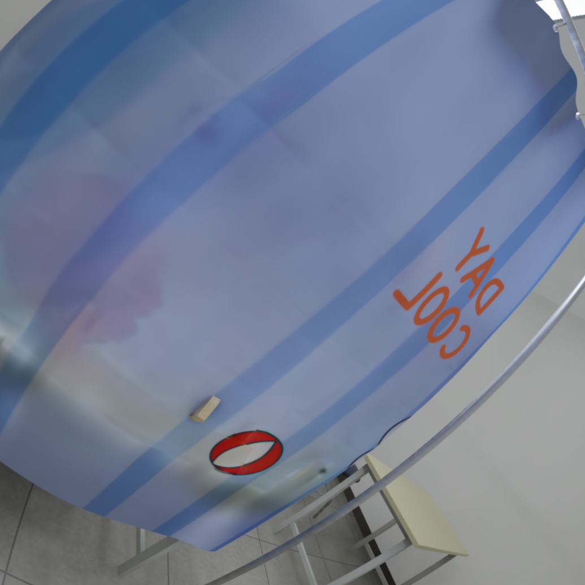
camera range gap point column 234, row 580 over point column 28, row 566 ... 59.1 centimeters
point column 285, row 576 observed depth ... 141.5 centimeters
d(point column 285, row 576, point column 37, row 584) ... 130.7 centimeters
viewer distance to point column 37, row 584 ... 54.7 centimeters
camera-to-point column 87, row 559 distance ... 76.2 centimeters
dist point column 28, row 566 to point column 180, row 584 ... 60.8 centimeters
